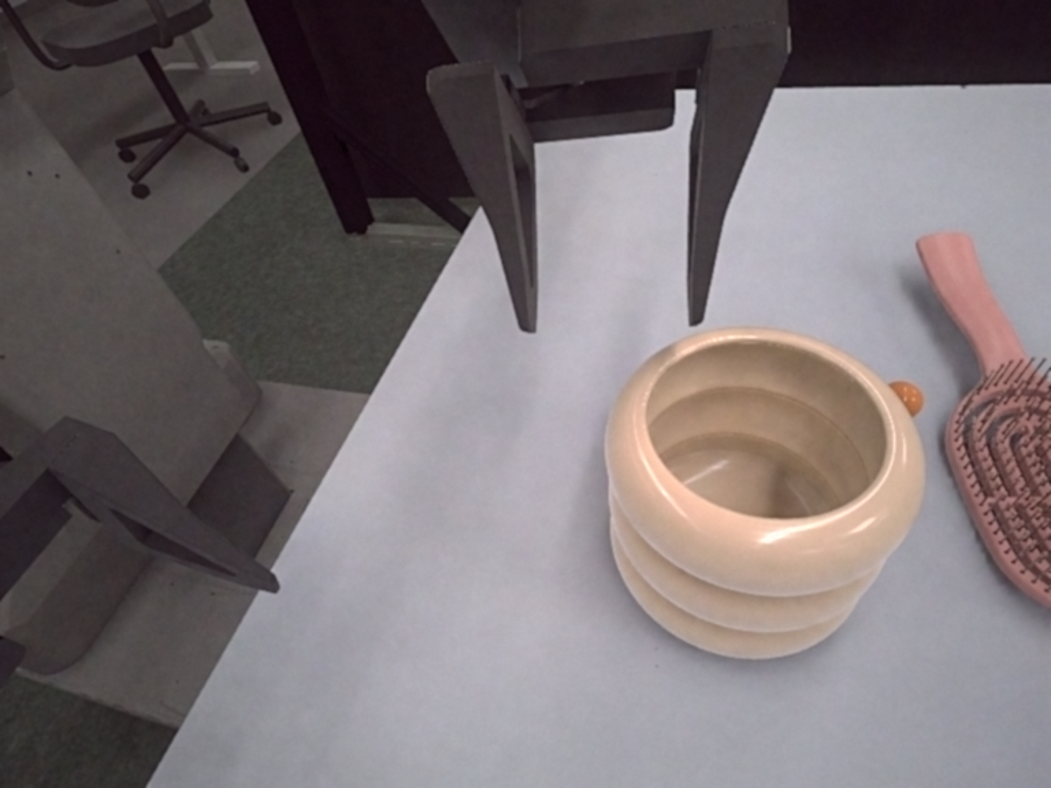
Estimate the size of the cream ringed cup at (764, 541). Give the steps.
True size ≈ 12.3 cm
Endpoints: (764, 327), (764, 658)
Size in the image = 658 - 327 = 331 px
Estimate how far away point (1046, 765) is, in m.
0.204
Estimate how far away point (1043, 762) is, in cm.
20.5
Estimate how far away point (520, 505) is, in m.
0.299
